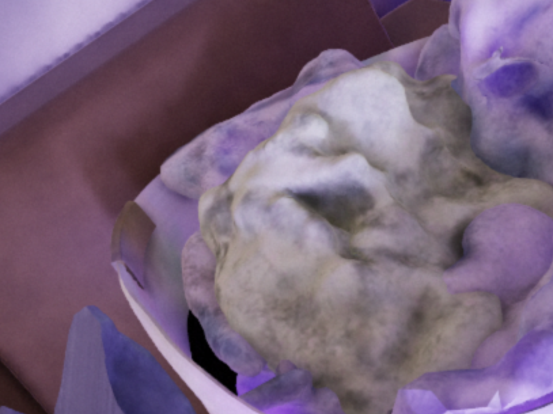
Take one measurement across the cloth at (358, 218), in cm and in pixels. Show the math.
Real size ≈ 19.2 cm
Endpoints: (277, 131), (479, 347)
Apparent size = √((479 - 277)² + (347 - 131)²) = 296 px
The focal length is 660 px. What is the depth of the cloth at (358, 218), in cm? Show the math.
Depth = focal length × real size / apparent size = 660 × 19.2 / 296 = 42.8 cm
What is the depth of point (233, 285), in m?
0.444
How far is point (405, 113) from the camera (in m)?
0.444
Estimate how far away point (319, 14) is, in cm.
68.4
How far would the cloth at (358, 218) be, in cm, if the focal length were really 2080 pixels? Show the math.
Depth = focal length × real size / apparent size = 2080 × 19.2 / 296 = 134.9 cm
